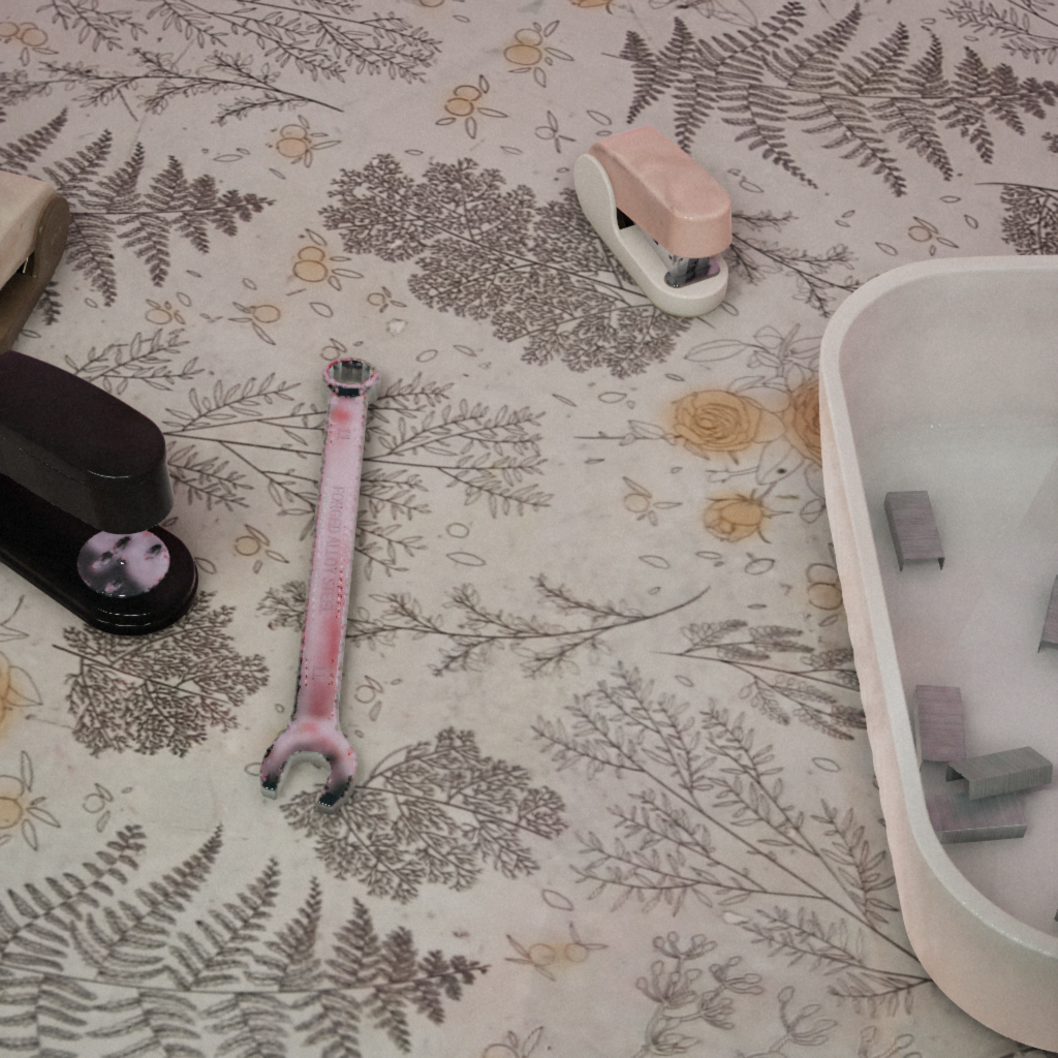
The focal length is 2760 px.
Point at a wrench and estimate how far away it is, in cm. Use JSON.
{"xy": [324, 634], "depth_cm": 78.7}
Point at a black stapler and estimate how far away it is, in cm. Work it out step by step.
Location: (129, 581)
Edge pixels: (99, 387), (99, 629)
Span in pixels = 629 - 387 = 242 px
Actual span: about 7.1 cm
Distance from the camera = focal length * actual span / span in pixels = 2760 * 7.1 / 242 = 81.0 cm
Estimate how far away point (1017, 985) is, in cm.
67.9
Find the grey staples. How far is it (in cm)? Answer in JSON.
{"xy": [1015, 775], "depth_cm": 76.0}
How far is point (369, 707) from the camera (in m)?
0.780
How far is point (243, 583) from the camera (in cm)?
80.7
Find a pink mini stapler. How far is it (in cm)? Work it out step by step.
Location: (654, 179)
Edge pixels: (603, 138), (725, 293)
Span in pixels = sqrt((725 - 603)^2 + (293 - 138)^2) = 197 px
Actual span: about 6.5 cm
Distance from the camera = focal length * actual span / span in pixels = 2760 * 6.5 / 197 = 91.1 cm
